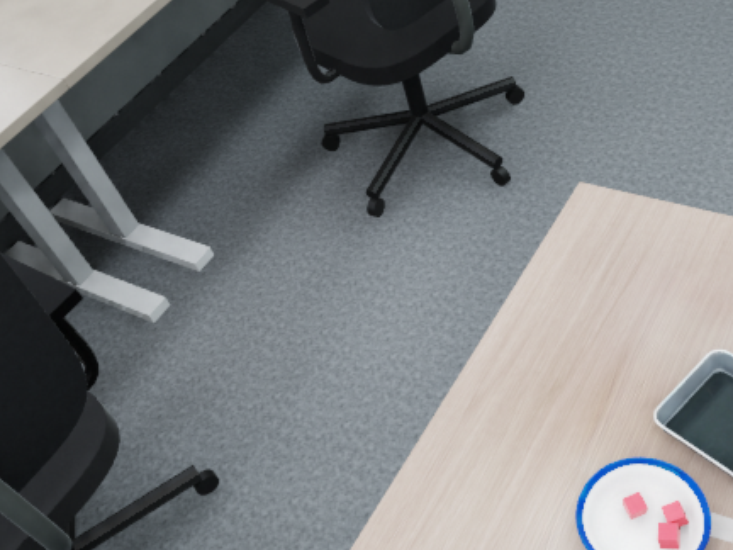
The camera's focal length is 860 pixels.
<question>The blue rimmed white dish at [608, 537] closer than 7 feet to the lens? Write 1 for yes and 0 for no.</question>
<answer>1</answer>
<question>Looking at this photo, is point [428, 401] farther from the camera than the grey tray at [664, 413]? Write 1 for yes and 0 for no.</question>
<answer>1</answer>
<question>Could you tell me how far apart point [699, 111] and the blue rimmed white dish at [608, 537] really are? Answer in feet. A rough figure will do. Spell it out.</question>
<answer>six feet</answer>
